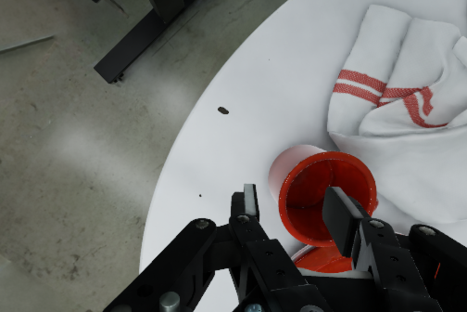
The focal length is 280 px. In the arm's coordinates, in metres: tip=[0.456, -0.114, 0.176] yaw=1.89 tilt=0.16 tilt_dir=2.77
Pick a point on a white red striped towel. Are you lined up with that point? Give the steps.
White red striped towel: pixel (409, 102)
Going straight down, the gripper lands at: (249, 149)
Gap right in the picture ≈ 0.160 m
Gap up in the picture ≈ 0.059 m
Picture right, in the arm's axes = (cos(yaw), sin(yaw)) = (cos(1.89), sin(1.89)) = (-0.314, 0.949)
Picture up, in the arm's axes = (-sin(yaw), cos(yaw)) = (-0.949, -0.314)
Move = gap right · picture right + gap up · picture up = 0.160 · (-0.314, 0.949) + 0.059 · (-0.949, -0.314) = (-0.106, 0.133) m
Target = tip + move = (0.456, -0.114) + (-0.106, 0.133) = (0.350, 0.019) m
Distance to move = √((-0.106)² + 0.133²) = 0.170 m
Lined up (within 0.02 m)? 0.170 ≥ 0.02, so no
